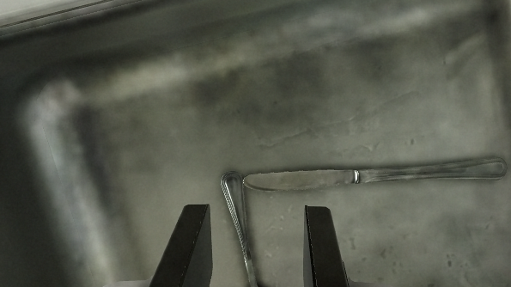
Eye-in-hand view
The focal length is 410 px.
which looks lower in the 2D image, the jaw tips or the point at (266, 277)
the point at (266, 277)
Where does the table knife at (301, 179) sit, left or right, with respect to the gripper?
right
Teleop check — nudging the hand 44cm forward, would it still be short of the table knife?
no
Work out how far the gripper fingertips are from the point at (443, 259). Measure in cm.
30.7
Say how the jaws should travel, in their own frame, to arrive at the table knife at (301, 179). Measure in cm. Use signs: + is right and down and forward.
2.7, 8.4, 21.3
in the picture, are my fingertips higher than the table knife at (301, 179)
no
